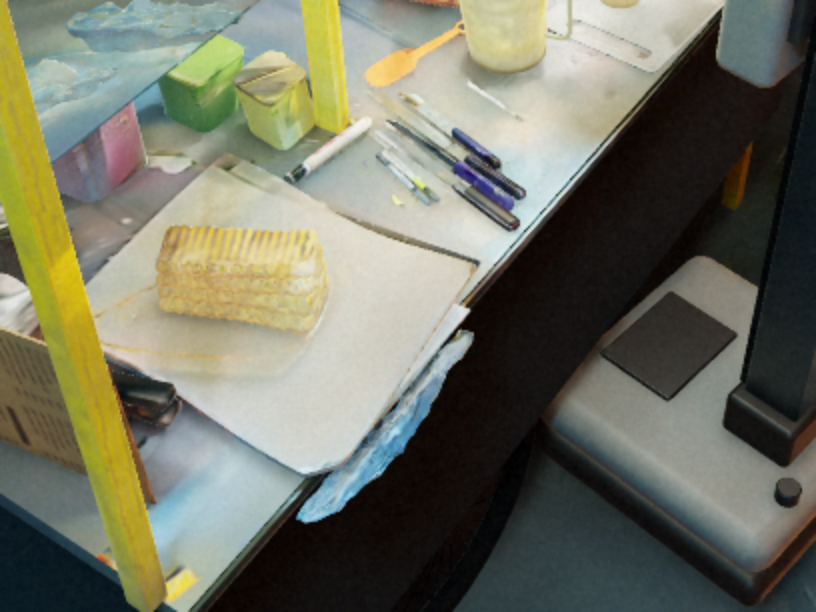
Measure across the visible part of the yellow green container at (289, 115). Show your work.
Real size: about 8.6 cm
Opposite edges: (248, 122), (311, 106)
Apparent size = sqrt((311 - 248)^2 + (122 - 106)^2) = 65 px
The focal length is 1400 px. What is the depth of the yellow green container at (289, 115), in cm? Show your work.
Depth = focal length * real size / apparent size = 1400 * 8.6 / 65 = 185.2 cm
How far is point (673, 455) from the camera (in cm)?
226.0
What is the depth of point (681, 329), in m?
2.442
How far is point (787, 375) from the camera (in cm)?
215.1
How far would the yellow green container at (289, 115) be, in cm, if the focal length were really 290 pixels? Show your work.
Depth = focal length * real size / apparent size = 290 * 8.6 / 65 = 38.4 cm
